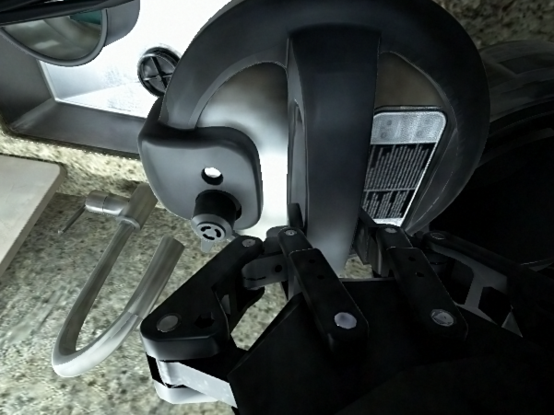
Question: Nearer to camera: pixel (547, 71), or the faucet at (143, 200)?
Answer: pixel (547, 71)

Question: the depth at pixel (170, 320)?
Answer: 7.8 cm

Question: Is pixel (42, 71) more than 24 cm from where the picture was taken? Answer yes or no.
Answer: yes

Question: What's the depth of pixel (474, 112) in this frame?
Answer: 15.2 cm

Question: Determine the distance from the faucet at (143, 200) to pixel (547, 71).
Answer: 59.9 cm

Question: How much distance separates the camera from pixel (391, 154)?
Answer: 16.9 cm

